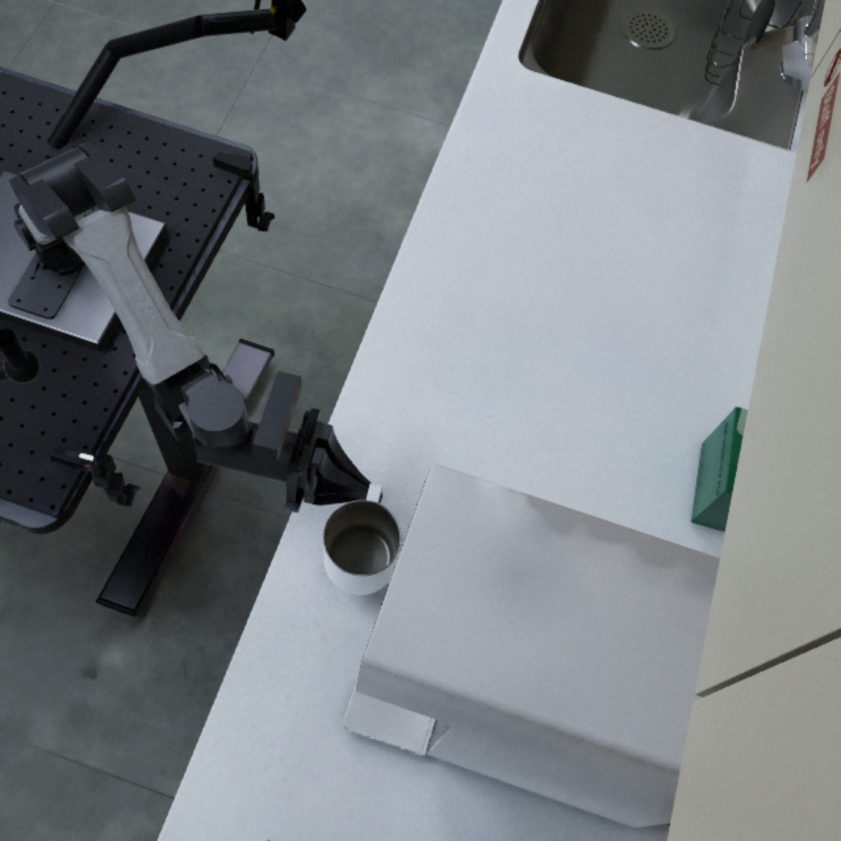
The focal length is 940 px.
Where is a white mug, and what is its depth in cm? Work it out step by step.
Pixel: (362, 560)
Edges: (324, 558), (399, 526)
Size in pixels = √((399 - 324)² + (558 - 526)²) = 82 px
True size ≈ 8.6 cm
Distance = focal length × true size / size in pixels = 940 × 8.6 / 82 = 98.6 cm
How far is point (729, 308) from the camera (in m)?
1.345
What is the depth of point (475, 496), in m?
0.773
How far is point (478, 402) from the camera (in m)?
1.245
